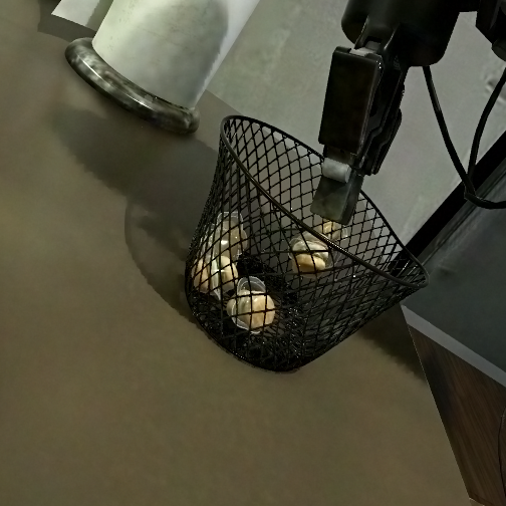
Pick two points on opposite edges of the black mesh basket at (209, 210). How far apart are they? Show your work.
Physical size: about 14.3 cm
Edge pixels: (214, 171), (345, 339)
Size in pixels = sqrt((345 - 214)^2 + (339 - 171)^2) = 213 px
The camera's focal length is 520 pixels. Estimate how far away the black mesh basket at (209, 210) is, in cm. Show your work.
Distance = focal length * physical size / size in pixels = 520 * 14.3 / 213 = 34.9 cm
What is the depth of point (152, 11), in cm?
55.2
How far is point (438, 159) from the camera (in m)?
1.555
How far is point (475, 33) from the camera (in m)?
1.416
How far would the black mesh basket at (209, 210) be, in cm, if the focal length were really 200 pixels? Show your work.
Distance = focal length * physical size / size in pixels = 200 * 14.3 / 213 = 13.4 cm
